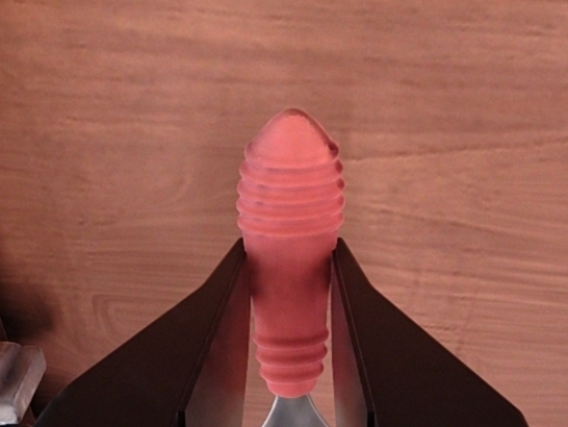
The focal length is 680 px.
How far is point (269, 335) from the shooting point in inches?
6.60

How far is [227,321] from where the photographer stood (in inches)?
5.08

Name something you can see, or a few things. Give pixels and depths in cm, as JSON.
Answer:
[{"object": "spoon", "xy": [290, 305], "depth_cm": 16.2}]

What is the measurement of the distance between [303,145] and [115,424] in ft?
0.193

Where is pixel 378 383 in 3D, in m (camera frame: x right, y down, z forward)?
(0.014, 0.025, 0.102)

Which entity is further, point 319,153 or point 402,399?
point 319,153

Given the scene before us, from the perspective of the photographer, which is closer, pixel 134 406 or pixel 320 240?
pixel 134 406

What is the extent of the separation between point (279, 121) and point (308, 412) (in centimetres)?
9.1

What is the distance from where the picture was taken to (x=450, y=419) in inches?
3.66

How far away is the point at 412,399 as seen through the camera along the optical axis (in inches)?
3.84

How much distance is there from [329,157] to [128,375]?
0.054 m

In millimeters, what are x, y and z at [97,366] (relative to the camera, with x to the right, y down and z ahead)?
(-29, 24, 108)

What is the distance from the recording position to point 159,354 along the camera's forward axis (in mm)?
111

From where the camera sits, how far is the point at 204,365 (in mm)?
109

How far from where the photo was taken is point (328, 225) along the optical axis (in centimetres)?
14.5

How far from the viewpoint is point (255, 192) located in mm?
136

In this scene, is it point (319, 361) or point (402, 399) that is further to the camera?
point (319, 361)

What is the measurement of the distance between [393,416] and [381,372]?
11mm
